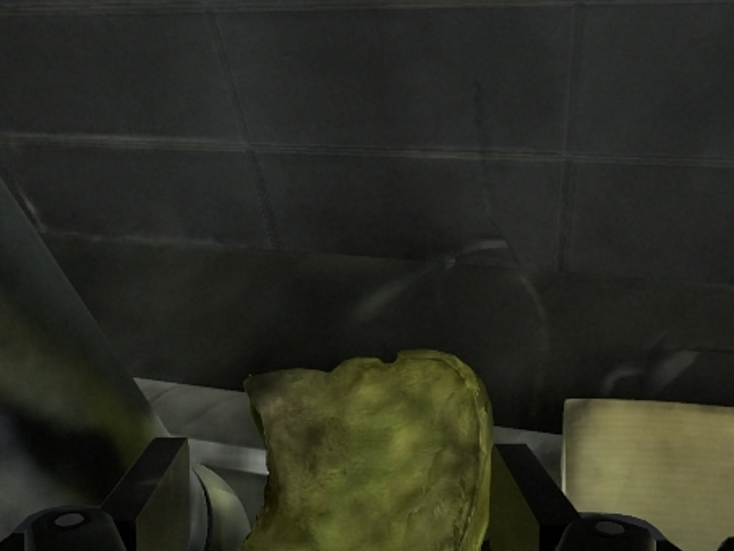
Question: distance from the point at (237,141) to the point at (715,307)?
(a) 3 inches
(b) 6 inches
Answer: b

Question: What is the true 3D distance from the point at (321,524) to the point at (588,240)?
(a) 5 inches
(b) 3 inches
(c) 11 inches
(d) 7 inches
Answer: a

Question: whether the point at (512,44) is farther from the viewer than the point at (388,214)
(a) Yes
(b) No
Answer: b

Question: Depth estimate for the point at (237,141), please.
(a) 4 inches
(b) 45 inches
(c) 21 inches
(d) 10 inches
Answer: d

Question: Tell me the distance between the camera and the point at (321,524).
(a) 4 inches
(b) 7 inches
(c) 1 inch
(d) 2 inches
Answer: b

